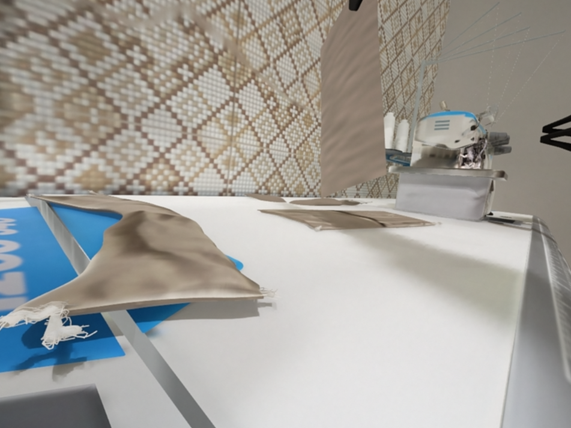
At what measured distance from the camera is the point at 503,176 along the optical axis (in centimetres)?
50.1

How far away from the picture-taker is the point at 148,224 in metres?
0.197

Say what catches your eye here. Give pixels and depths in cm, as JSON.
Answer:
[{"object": "taupe cloth", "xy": [155, 259], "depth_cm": 12.4}, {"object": "sewing machine component", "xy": [465, 185], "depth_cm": 53.9}, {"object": "taupe fabric panel", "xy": [380, 221], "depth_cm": 35.5}]

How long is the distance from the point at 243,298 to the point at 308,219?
9.06 inches

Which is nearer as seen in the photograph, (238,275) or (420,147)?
(238,275)

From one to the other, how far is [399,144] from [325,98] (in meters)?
0.793

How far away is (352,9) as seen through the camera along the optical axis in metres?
0.269

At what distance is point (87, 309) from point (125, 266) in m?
0.037

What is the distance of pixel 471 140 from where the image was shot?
579 mm

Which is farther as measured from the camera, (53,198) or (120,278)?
(53,198)

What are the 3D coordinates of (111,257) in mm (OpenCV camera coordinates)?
(-92, 23, 138)

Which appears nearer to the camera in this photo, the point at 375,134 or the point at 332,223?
the point at 375,134

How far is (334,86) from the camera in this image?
305mm

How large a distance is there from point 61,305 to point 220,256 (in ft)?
0.237

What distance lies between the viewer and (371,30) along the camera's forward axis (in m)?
0.249

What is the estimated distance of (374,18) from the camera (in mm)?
248

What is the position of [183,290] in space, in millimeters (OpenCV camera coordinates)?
(-37, 28, 95)

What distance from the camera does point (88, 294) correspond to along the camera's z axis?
89mm
